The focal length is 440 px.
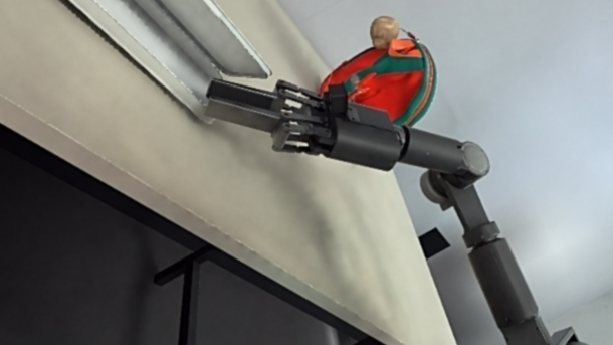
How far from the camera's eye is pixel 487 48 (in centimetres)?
125.7

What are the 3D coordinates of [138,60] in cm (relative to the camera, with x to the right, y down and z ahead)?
(-13.8, -10.3, 43.9)

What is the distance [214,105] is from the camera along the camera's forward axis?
46.2cm

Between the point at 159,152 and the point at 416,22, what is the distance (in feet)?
3.16

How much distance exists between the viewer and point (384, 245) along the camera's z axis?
2.794 ft

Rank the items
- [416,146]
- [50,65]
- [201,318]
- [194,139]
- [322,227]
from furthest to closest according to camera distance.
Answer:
[201,318] → [322,227] → [416,146] → [194,139] → [50,65]

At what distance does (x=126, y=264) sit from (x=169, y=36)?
3.588ft

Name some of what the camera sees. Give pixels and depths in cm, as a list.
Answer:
- white box (154,23): 50.1 cm

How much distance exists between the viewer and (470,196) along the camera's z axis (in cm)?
60.5

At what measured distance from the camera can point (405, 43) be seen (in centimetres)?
87.0

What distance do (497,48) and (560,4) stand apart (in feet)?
0.78

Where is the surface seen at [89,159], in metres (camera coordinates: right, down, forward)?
(-0.138, -0.013, 0.358)

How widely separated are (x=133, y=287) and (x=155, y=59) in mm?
1143

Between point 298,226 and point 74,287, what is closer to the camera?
point 298,226

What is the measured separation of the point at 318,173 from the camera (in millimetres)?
730

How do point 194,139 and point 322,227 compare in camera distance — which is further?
point 322,227

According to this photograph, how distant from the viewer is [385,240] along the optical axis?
0.88 m

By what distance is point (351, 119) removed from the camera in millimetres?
497
